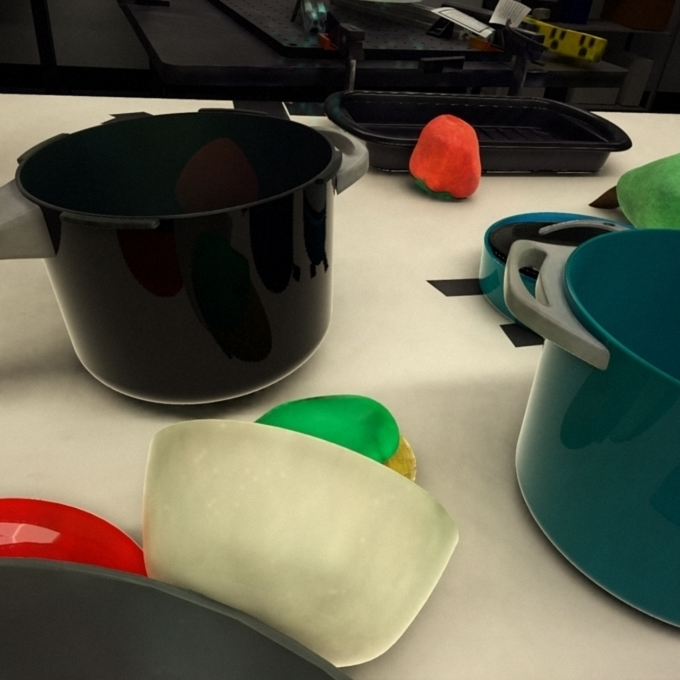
the red toy strawberry seen at [448, 174] camera range (cm): 43.5
depth of the black pot seen at [204, 200] (cm): 30.0
point [22, 392] depth value (cm): 24.8
